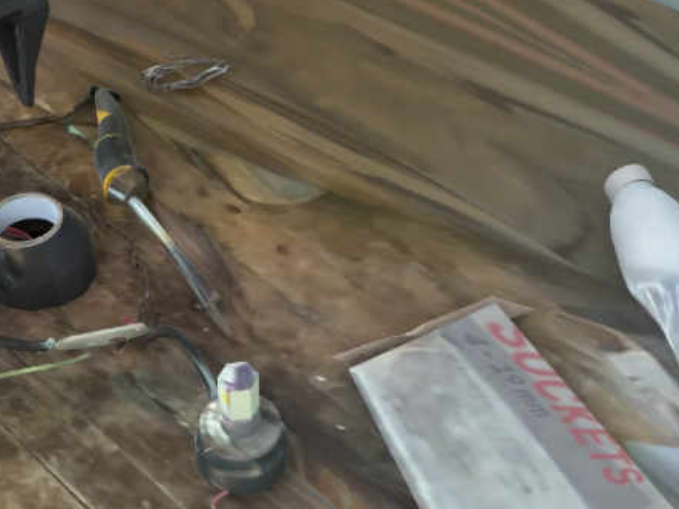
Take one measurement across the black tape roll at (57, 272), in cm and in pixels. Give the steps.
True size ≈ 7.9 cm
Edges: (14, 309), (60, 202)
Apparent size = √((60 − 14)² + (309 − 202)²) = 116 px
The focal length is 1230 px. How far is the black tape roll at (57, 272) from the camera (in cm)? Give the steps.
Distance from the camera = focal length × true size / apparent size = 1230 × 7.9 / 116 = 83.8 cm
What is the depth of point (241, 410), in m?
0.694
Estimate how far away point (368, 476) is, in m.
0.730
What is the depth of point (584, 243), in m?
0.838
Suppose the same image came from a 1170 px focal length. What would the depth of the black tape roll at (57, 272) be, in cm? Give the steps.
Distance from the camera = focal length × true size / apparent size = 1170 × 7.9 / 116 = 79.7 cm
